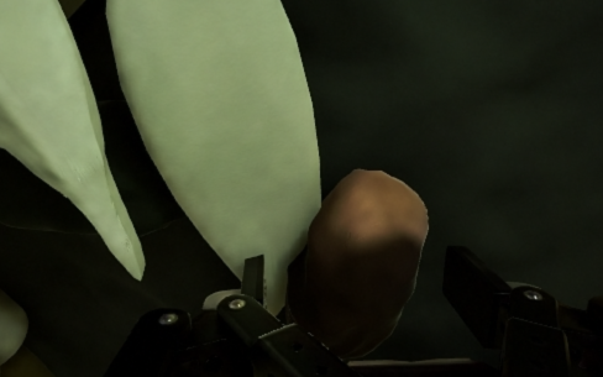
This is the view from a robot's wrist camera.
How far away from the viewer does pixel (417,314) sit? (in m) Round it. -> approx. 0.22 m
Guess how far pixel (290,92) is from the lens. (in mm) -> approx. 106 mm
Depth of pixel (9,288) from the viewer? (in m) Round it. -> approx. 0.23 m
